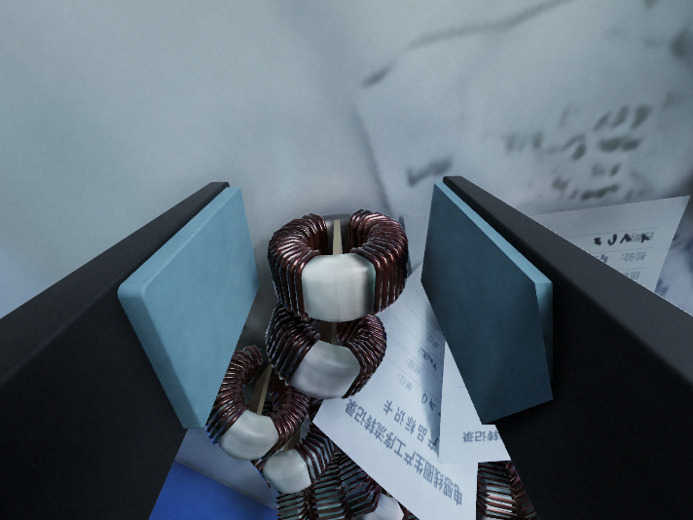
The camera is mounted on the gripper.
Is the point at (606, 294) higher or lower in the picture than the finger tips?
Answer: Lower.
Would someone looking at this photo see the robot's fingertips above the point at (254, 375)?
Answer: Yes.
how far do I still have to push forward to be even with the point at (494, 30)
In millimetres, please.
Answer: 21 millimetres.
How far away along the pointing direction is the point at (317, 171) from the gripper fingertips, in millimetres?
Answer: 21 millimetres.
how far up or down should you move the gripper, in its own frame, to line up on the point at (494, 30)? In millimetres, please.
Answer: Up: 46 millimetres.
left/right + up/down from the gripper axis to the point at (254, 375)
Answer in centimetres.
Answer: Left: 3.3 centimetres and down: 6.6 centimetres.
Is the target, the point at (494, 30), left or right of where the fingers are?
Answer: Right.
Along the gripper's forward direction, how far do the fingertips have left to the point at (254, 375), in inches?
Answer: 0.4 inches.
